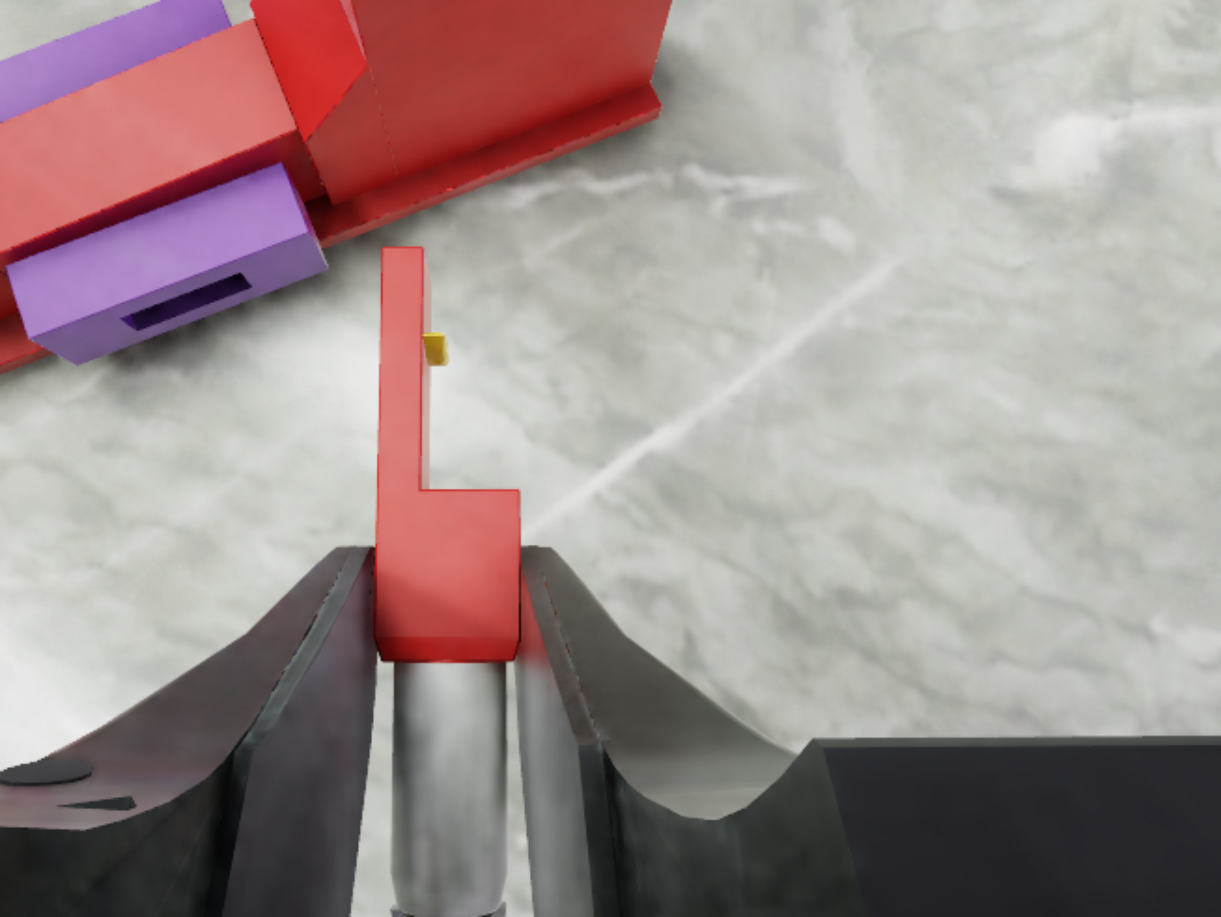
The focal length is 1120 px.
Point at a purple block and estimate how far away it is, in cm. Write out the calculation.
Position in the image: (114, 305)
Opposite edges: (22, 322), (307, 215)
Size in the image = sqrt((307 - 22)^2 + (322 - 215)^2) = 304 px
Physical size ≈ 5.5 cm
Depth = focal length * physical size / size in the image = 1120 * 5.5 / 304 = 20.3 cm
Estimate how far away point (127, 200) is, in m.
0.201
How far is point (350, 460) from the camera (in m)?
0.227
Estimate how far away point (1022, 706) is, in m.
0.216
